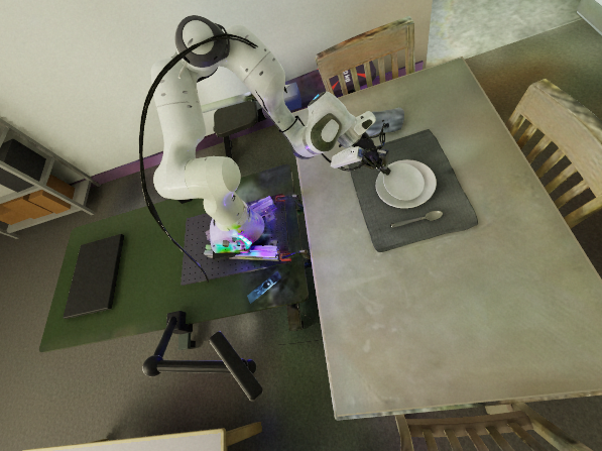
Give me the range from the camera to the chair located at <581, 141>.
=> roughly 87.3 centimeters
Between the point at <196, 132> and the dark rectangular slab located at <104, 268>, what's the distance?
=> roughly 91.7 centimeters
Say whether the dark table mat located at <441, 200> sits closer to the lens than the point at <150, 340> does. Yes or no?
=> yes
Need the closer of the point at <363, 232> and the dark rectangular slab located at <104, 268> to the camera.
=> the point at <363, 232>
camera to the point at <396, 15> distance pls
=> roughly 188.5 centimeters
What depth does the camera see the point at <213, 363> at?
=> roughly 75.4 centimeters
